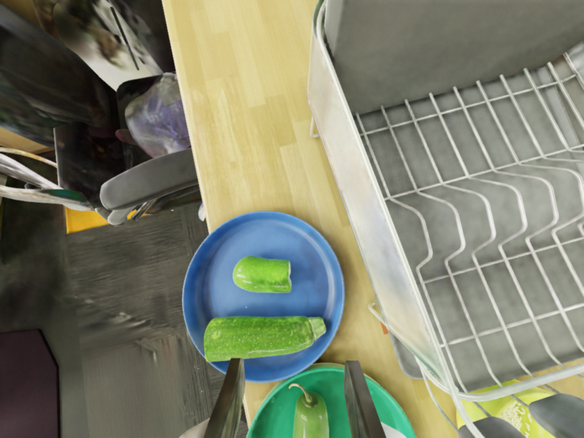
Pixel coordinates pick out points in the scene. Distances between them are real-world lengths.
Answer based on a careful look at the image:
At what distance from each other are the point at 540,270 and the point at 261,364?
1.029 feet

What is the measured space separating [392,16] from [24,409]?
1.870 m

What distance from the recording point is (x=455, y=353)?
195mm

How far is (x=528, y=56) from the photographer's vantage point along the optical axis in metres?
0.190

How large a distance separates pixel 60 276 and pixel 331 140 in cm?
155.5

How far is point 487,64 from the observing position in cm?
18.6

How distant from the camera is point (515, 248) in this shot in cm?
20.5

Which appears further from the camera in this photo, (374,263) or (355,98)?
(355,98)

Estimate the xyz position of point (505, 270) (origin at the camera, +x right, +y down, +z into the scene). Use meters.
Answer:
(0.247, 0.060, 0.203)

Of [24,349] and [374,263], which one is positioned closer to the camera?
[374,263]

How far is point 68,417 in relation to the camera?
85.7cm

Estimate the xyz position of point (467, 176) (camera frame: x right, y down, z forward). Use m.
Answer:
(0.193, -0.047, 0.193)

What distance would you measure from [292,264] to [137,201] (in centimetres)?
34.5

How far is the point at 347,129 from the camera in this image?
0.127 meters

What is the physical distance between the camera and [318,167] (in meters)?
0.247

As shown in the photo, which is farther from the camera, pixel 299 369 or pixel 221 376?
pixel 221 376

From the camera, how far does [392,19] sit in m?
0.116
